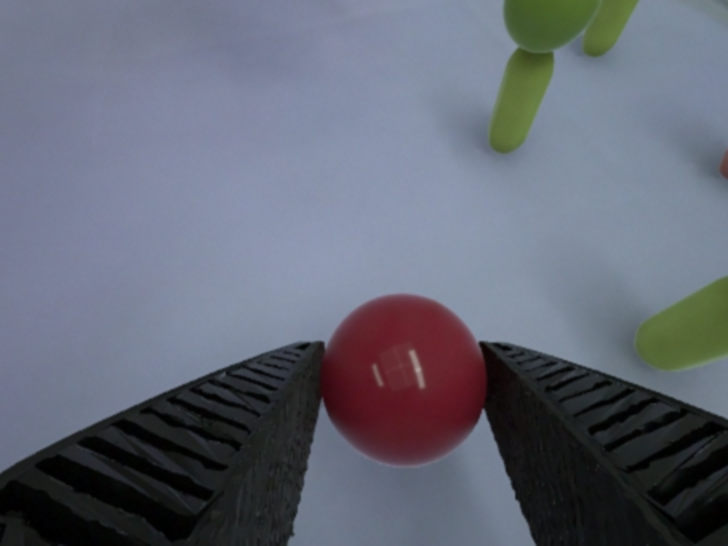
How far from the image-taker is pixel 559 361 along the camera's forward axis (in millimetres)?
64

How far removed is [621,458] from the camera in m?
0.039

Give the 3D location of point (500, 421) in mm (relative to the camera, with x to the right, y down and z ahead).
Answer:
(26, 29, 67)

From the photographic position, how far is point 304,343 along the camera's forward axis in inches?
2.99

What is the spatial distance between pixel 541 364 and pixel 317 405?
1.79 inches

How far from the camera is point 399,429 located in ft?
0.193

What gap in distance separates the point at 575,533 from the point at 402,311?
0.039 meters

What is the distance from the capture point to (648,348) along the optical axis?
0.120 m

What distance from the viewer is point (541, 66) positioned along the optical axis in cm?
14.2

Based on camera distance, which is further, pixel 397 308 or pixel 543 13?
pixel 543 13

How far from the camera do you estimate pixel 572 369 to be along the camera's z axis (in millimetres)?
61

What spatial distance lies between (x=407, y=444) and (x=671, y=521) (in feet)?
0.116

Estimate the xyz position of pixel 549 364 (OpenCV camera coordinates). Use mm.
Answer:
(34, 17, 63)

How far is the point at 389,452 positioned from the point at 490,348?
1.12 inches

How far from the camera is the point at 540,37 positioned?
0.414ft

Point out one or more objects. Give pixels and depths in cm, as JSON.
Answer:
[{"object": "red ball", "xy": [416, 365], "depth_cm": 5.9}]

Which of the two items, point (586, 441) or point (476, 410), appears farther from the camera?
point (476, 410)

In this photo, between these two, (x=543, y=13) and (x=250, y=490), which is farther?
(x=543, y=13)
